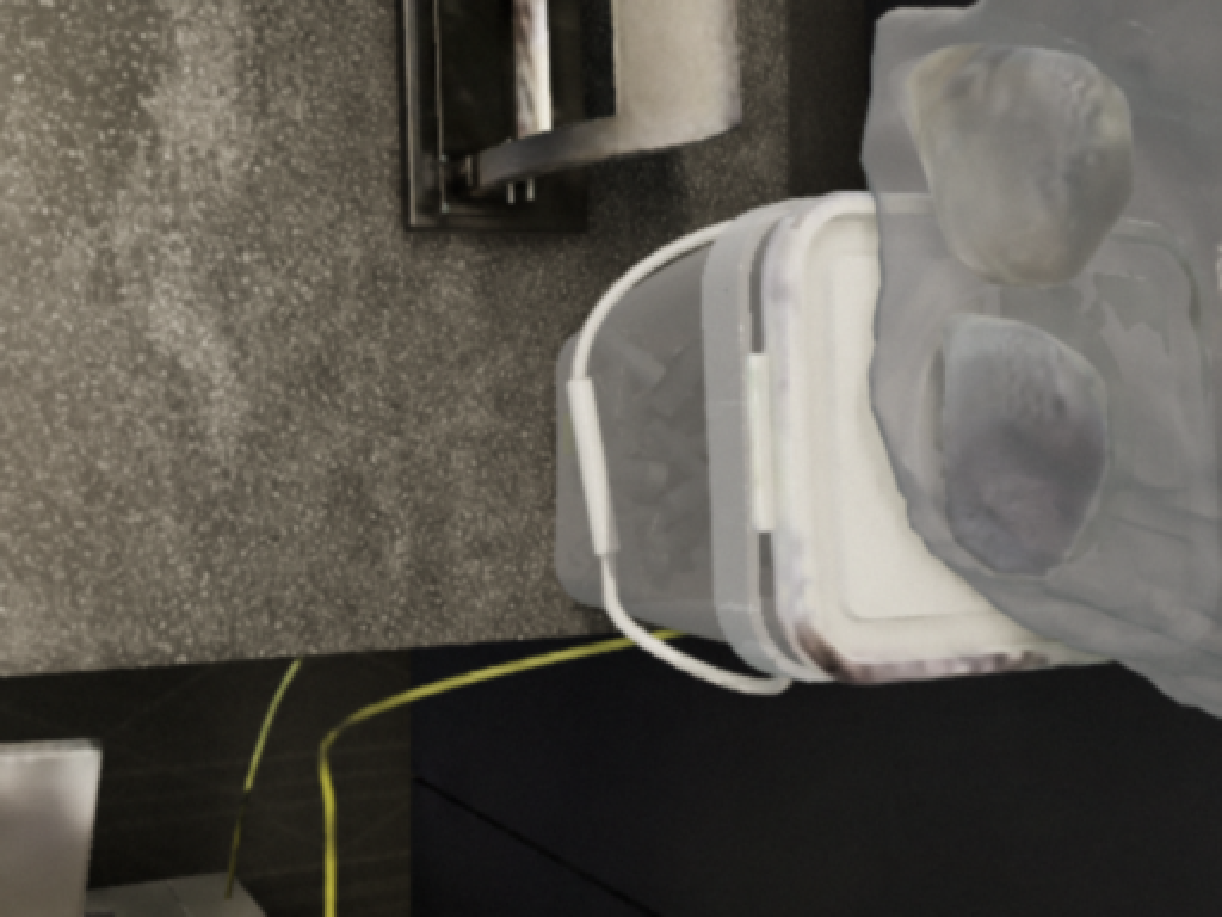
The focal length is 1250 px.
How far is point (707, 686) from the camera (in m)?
0.946
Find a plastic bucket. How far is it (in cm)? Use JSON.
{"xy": [688, 493], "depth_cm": 52.7}
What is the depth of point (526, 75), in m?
0.648
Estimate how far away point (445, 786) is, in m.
1.430
